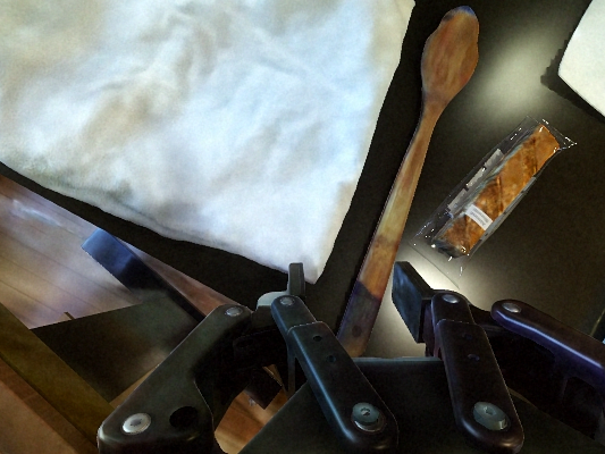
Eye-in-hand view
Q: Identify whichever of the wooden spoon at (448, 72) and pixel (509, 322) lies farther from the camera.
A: the wooden spoon at (448, 72)
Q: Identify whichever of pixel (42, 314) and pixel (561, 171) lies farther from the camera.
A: pixel (42, 314)
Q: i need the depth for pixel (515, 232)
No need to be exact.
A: about 11 inches
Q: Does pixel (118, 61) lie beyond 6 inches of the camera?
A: yes
